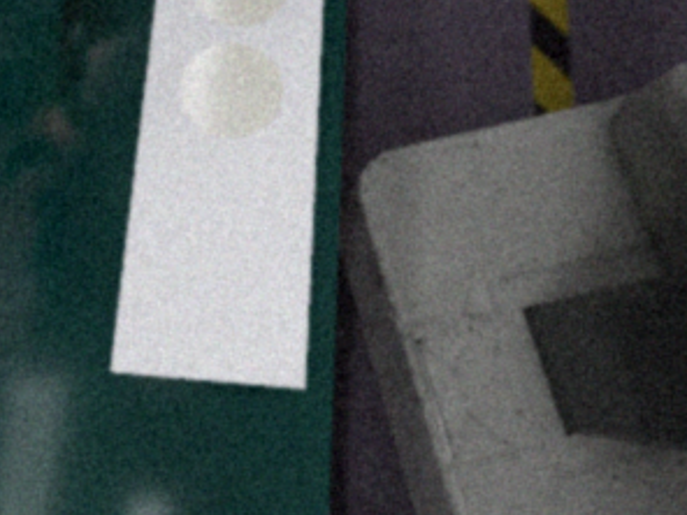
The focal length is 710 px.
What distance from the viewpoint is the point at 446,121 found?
1054 mm

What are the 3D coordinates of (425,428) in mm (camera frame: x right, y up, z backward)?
(72, -159, -736)

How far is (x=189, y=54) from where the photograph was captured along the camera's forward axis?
0.826ft

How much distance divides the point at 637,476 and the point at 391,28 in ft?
2.16

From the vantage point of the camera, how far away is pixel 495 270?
0.76 meters

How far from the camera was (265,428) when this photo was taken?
0.24 meters

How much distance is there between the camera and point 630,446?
755mm

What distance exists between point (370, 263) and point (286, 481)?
21.68 inches

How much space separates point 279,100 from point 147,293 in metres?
0.08

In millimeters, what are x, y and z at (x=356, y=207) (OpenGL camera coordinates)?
(9, 57, -778)

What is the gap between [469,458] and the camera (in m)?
0.73

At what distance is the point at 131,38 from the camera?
25.3 cm

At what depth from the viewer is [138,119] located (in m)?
0.25

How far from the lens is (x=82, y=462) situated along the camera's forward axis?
9.00 inches

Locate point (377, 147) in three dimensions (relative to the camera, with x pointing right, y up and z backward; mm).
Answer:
(43, 162, -1032)
